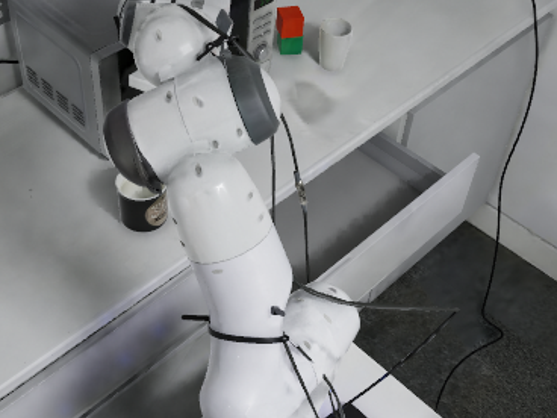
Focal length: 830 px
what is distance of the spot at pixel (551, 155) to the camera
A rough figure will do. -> 2.4 m
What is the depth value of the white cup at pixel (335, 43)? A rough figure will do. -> 1.8 m
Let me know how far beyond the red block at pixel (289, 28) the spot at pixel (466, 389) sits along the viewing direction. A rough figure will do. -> 0.5 m
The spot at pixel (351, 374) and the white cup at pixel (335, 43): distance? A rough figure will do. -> 0.7 m
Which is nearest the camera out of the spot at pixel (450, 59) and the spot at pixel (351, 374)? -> the spot at pixel (351, 374)
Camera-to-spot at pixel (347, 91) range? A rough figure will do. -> 1.8 m
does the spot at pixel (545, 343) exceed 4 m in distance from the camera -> no
